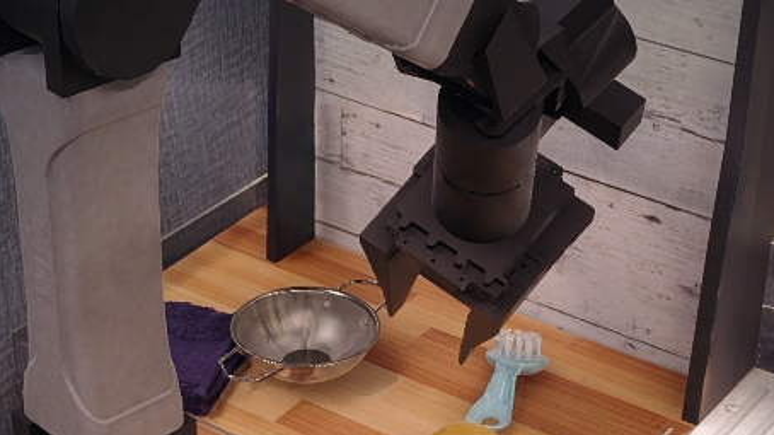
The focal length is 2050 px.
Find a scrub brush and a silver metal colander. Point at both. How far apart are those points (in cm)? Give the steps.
Scrub brush: pixel (495, 403), depth ≈ 129.4 cm
Silver metal colander: pixel (294, 318), depth ≈ 135.7 cm
Gap in the image plane ≈ 14.2 cm
Depth gap = 135.7 - 129.4 = 6.3 cm
Straight-line distance = √(gap in the image plane² + depth gap²) = √(14.2² + 6.3²) = 15.5 cm
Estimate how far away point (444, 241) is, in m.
1.18
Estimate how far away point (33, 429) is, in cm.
99.1
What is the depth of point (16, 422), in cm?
99.7
